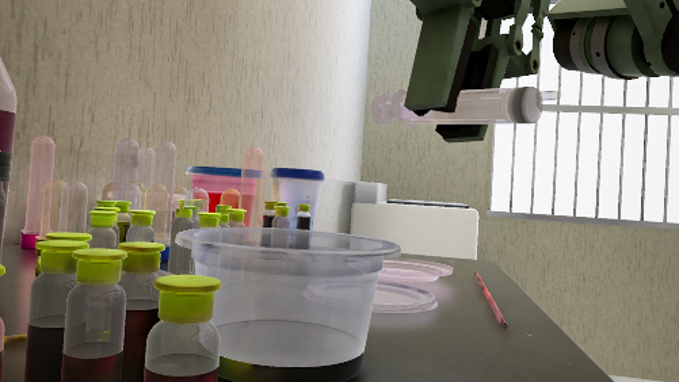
**Question:** What's the distance between the test tube near <76, 199> and the clear plastic syringe near <498, 103>, in cm? Answer in a sentence.
**Answer:** They're about 39.7 cm apart.

**Question:** Can you tell how far the surface at <270, 381> is from the camera, in cm? Answer in a sentence.
**Answer:** I'd say 23.0 cm.

**Question:** From the camera's point of view, which is nearer: the dark liquid vial near <176, 336> or the surface at <87, 253>? Tell me briefly.
**Answer:** The dark liquid vial near <176, 336>.

